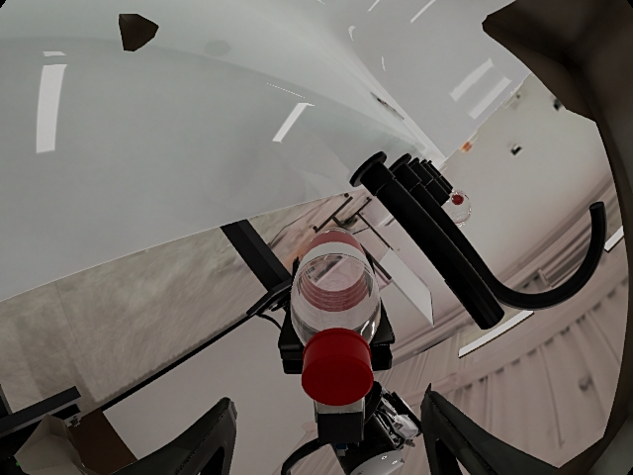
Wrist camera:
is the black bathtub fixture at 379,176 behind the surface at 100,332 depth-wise no
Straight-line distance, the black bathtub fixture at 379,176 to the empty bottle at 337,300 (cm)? 13.4 centimetres
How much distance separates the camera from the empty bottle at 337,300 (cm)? 13.8 centimetres
